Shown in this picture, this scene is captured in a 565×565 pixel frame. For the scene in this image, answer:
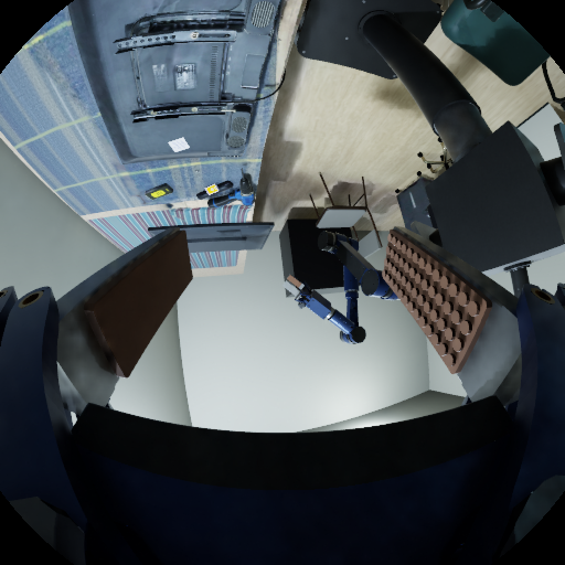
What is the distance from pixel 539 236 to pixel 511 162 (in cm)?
14.1

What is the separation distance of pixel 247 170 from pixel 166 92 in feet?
1.650

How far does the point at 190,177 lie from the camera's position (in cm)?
84.0

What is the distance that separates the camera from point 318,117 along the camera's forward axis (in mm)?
1474

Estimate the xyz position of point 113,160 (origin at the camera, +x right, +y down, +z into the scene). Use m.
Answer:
(-0.591, -0.426, 0.624)

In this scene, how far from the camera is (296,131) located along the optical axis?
1.619 metres

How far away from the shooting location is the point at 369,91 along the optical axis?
1202 millimetres

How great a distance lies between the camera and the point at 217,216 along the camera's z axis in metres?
1.216

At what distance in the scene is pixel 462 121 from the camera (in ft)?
1.158

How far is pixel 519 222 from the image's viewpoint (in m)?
0.270

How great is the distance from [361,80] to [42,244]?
1.924 m

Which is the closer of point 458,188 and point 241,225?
point 458,188

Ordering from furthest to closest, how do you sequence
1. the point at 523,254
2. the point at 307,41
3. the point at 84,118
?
1. the point at 307,41
2. the point at 84,118
3. the point at 523,254

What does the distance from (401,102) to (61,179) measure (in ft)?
6.768

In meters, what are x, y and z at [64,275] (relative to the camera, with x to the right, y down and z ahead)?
(-0.977, -0.032, 0.774)

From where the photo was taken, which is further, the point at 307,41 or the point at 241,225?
the point at 241,225

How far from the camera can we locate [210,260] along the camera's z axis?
6.445ft
